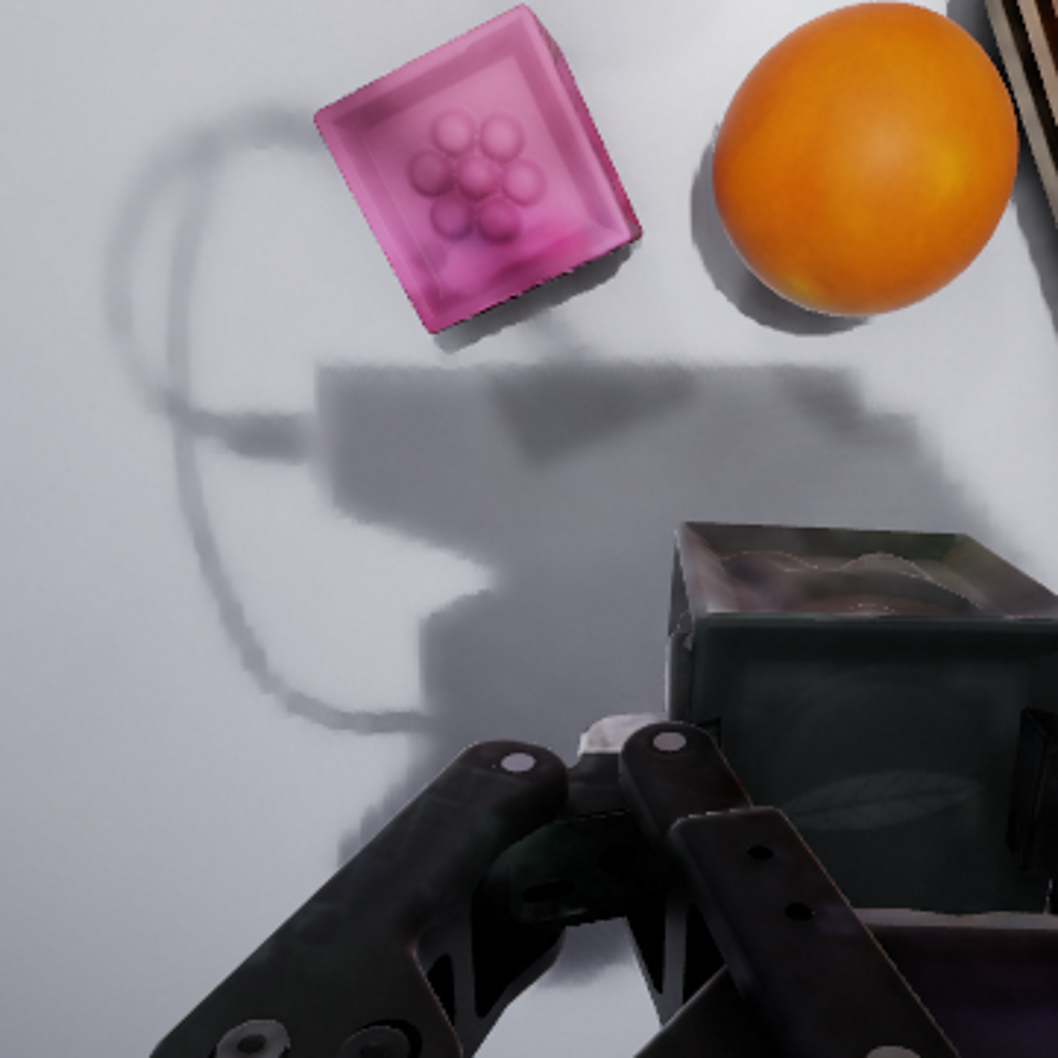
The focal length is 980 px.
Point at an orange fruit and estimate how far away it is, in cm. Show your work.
Pixel: (868, 118)
Edge pixels: (762, 56), (969, 263)
Size in the image = √((969 - 762)² + (263 - 56)²) = 293 px
True size ≈ 6.6 cm
Distance from the camera = focal length · true size / size in the image = 980 · 6.6 / 293 = 22.1 cm
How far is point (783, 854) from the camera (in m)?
0.094
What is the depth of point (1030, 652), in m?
0.136
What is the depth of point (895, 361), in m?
0.291
